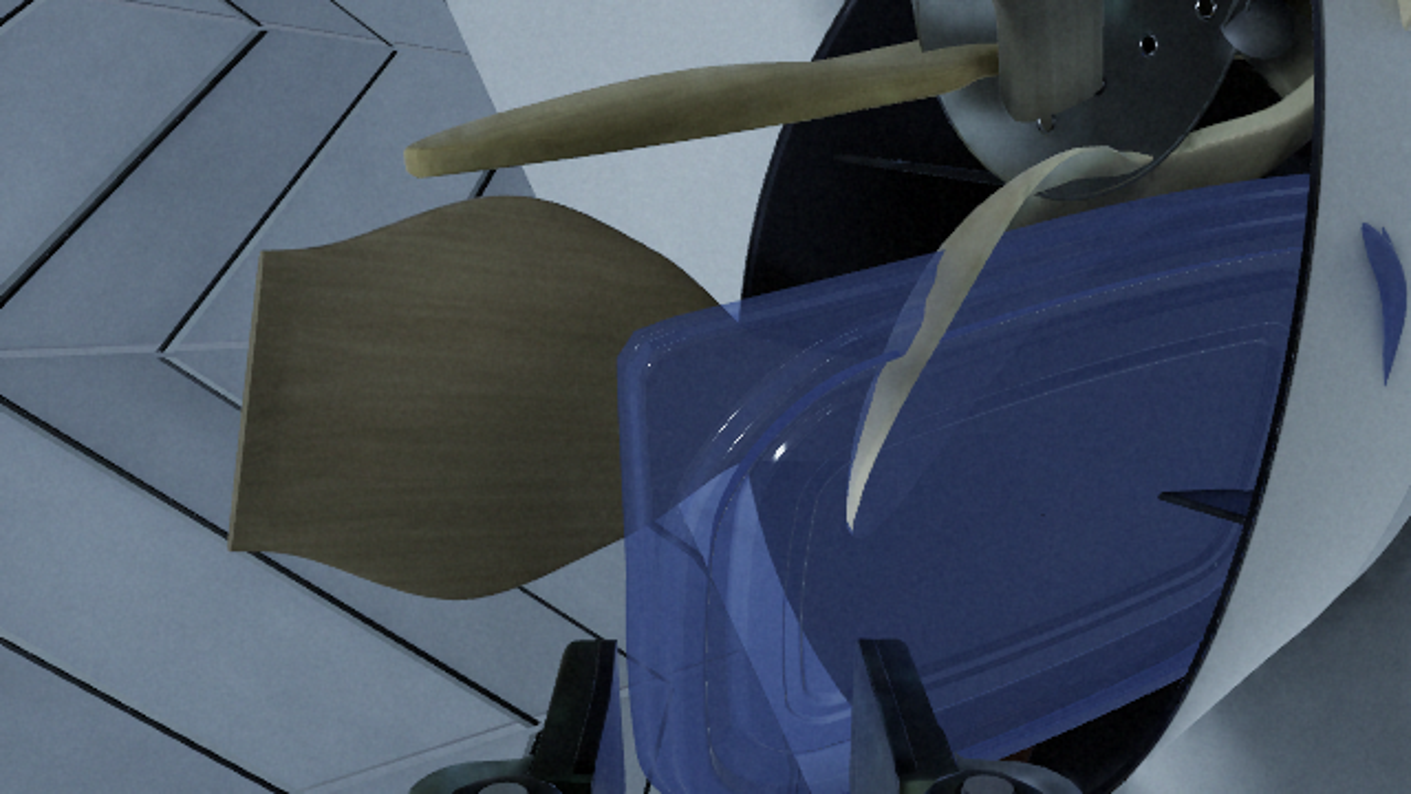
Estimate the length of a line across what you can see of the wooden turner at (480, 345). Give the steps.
Real size ≈ 6.5 cm
Endpoints: (452, 599), (497, 196)
Apparent size = √((497 - 452)² + (599 - 196)²) = 406 px
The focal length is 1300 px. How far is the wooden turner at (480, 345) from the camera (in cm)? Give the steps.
Depth = focal length × real size / apparent size = 1300 × 6.5 / 406 = 20.8 cm
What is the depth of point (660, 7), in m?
0.513
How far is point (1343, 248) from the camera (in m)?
0.216
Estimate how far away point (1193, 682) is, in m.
0.228
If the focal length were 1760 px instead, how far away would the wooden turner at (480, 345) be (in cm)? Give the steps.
Depth = focal length × real size / apparent size = 1760 × 6.5 / 406 = 28.2 cm
